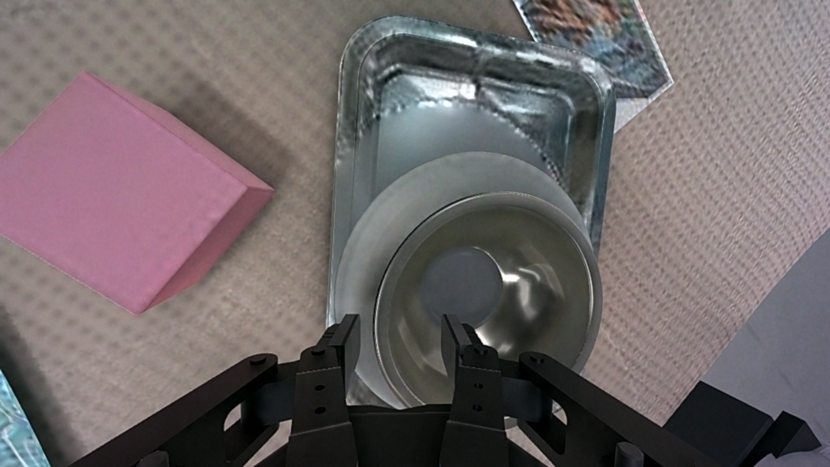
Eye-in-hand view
Question: Which way, and how far, should the hand shift sideways to be centered on the spot at (510, 160)?
Answer: right by 70 millimetres

Question: Which way, and how far, should the hand shift sideways to be centered on the spot at (471, 215)?
Answer: right by 45 millimetres

Question: Which way, and how far, should the hand shift sideways to be centered on the spot at (746, 10)?
Answer: right by 293 millimetres

Question: From the camera, how far is the spot at (510, 160)?
Answer: 192 millimetres

Question: Would the jaws have to travel up or down in the wrist-cam image to be aimed directly at the spot at (471, 215)?
Answer: up

